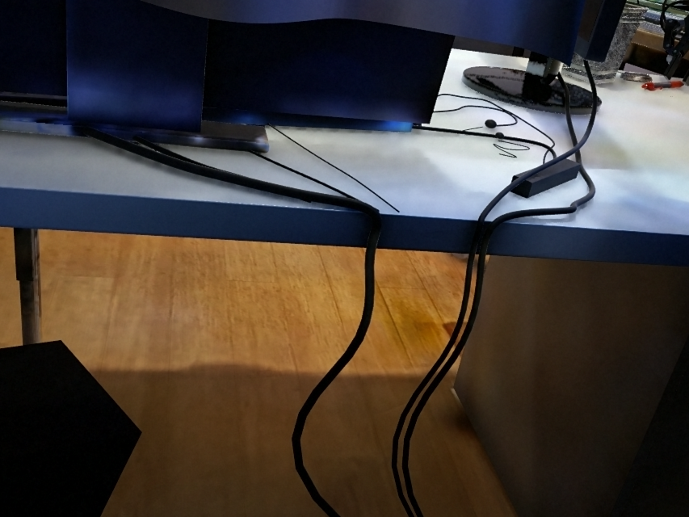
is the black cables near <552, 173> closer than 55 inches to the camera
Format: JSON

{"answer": true}

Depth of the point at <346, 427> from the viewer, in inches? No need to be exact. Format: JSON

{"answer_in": 58}

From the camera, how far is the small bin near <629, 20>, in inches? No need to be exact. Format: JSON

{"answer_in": 46}

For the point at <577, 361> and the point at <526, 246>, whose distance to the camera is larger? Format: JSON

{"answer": "point at <577, 361>"}

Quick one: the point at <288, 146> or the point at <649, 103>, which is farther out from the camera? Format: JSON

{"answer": "point at <649, 103>"}

